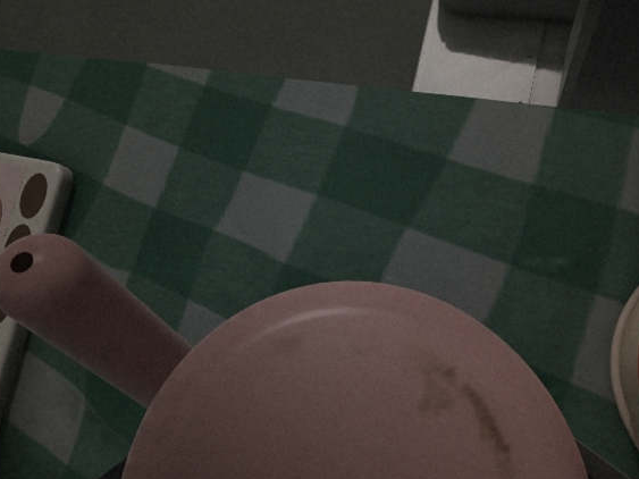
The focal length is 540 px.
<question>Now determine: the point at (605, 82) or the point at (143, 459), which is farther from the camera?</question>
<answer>point at (605, 82)</answer>
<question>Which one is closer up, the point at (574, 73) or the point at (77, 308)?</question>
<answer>point at (77, 308)</answer>
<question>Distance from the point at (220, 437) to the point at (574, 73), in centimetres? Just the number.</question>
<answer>58.1</answer>
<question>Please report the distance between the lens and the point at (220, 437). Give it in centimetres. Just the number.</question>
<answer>7.9</answer>
